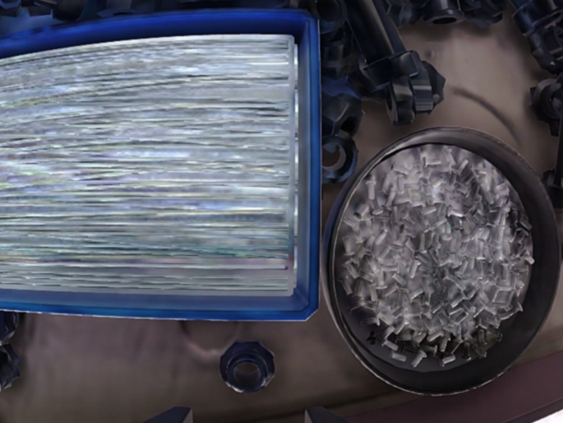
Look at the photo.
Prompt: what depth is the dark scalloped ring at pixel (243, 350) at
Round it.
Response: 13 cm.

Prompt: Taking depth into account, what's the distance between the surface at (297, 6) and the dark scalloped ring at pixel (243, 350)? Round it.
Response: 11 cm.

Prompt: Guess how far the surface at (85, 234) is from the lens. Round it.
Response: 9 cm.

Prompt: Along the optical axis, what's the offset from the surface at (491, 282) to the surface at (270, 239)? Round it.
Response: -4 cm.

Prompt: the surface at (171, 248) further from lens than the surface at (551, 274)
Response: No.

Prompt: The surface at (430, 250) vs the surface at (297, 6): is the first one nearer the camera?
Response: No.

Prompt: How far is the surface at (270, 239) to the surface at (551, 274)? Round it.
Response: 11 cm.

